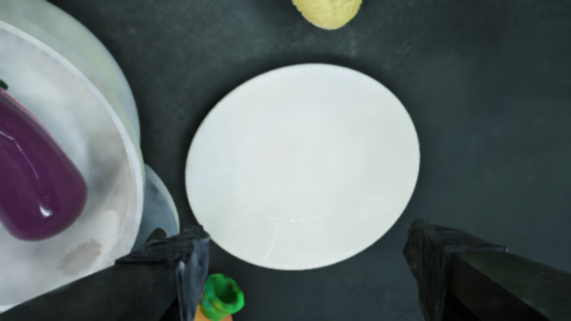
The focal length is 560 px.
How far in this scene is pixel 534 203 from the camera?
0.909ft

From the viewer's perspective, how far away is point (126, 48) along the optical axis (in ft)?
0.698

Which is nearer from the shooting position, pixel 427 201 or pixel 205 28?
pixel 205 28

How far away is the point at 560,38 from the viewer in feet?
0.770

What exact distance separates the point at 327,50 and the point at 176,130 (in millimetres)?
71

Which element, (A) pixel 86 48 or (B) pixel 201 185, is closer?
(A) pixel 86 48

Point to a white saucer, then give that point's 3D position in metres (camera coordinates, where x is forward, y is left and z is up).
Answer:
[312,167], at (0.246, -0.012, -0.003)

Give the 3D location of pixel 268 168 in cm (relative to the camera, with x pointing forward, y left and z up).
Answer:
(24.3, 0.7, -0.4)

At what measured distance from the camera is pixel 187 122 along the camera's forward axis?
23.1 centimetres

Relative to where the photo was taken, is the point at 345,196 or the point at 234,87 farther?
the point at 345,196

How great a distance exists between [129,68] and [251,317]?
145 mm

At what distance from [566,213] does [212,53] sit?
196mm

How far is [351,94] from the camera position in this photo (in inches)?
8.86

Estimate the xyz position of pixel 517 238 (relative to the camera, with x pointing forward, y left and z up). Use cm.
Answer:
(28.7, -12.0, -4.0)

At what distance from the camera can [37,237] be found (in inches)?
8.17

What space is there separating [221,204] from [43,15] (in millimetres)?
106

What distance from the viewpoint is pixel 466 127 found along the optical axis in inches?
9.84

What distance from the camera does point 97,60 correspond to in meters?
0.183
